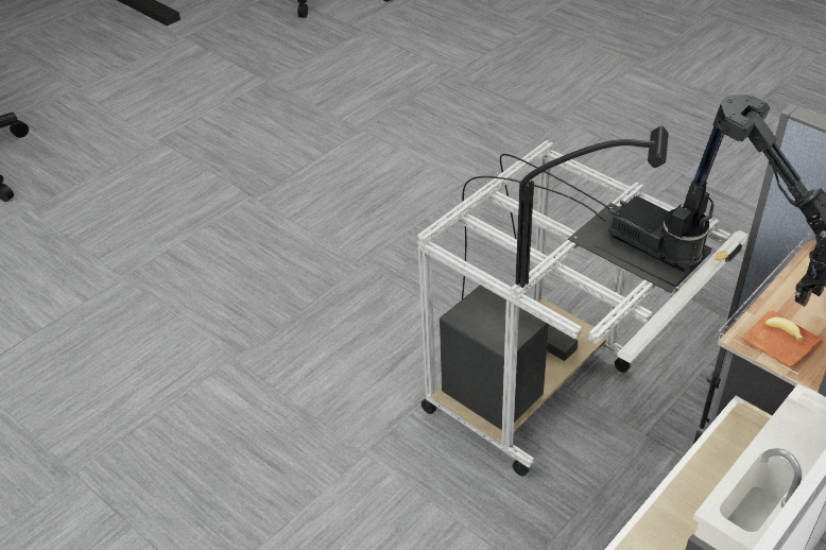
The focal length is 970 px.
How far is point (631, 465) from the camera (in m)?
2.394
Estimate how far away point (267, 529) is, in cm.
226.5
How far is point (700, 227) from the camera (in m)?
1.956
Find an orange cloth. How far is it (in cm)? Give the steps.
Position in the image: (777, 344)
Edges: (755, 323), (806, 353)
Span in the image = sqrt((806 - 755)^2 + (353 - 323)^2) = 59 px
Actual span: about 11.1 cm
Depth = focal length * actual span / span in the image = 970 * 11.1 / 59 = 182.5 cm
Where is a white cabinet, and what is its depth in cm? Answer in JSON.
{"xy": [626, 528], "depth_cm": 170.9}
